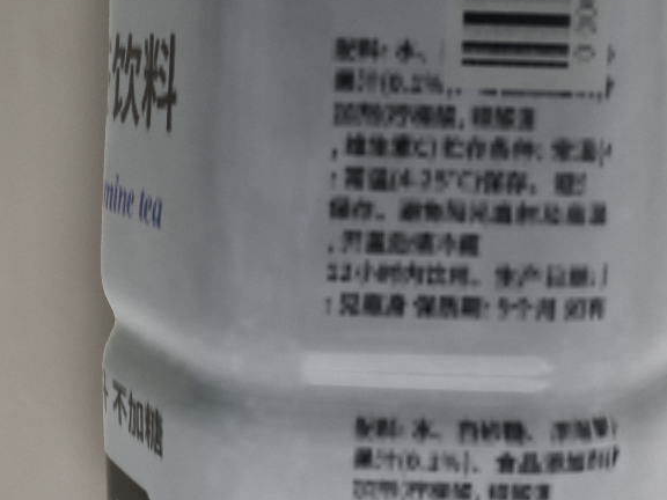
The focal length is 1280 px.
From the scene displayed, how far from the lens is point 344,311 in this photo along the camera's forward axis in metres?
0.107

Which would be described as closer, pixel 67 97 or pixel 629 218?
pixel 629 218

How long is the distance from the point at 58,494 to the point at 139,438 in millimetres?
56

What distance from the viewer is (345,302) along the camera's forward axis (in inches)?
4.21

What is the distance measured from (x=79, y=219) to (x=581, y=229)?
0.083 meters

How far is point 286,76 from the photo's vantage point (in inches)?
4.14

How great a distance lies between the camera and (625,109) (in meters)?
0.107

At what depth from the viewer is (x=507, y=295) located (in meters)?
0.107

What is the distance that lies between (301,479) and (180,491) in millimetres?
14

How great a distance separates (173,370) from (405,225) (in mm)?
28

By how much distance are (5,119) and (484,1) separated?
8.4cm

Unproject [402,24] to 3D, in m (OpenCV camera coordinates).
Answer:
(0.006, -0.018, 0.104)

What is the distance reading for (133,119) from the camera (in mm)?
123

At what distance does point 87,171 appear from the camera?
0.168 meters

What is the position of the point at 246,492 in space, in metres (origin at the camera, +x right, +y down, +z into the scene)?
(-0.008, 0.021, 0.111)

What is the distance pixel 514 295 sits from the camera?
0.107 metres

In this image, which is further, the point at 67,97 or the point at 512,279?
the point at 67,97

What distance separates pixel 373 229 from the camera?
0.348 ft

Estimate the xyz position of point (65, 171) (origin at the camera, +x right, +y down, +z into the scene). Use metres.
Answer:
(-0.035, -0.010, 0.168)
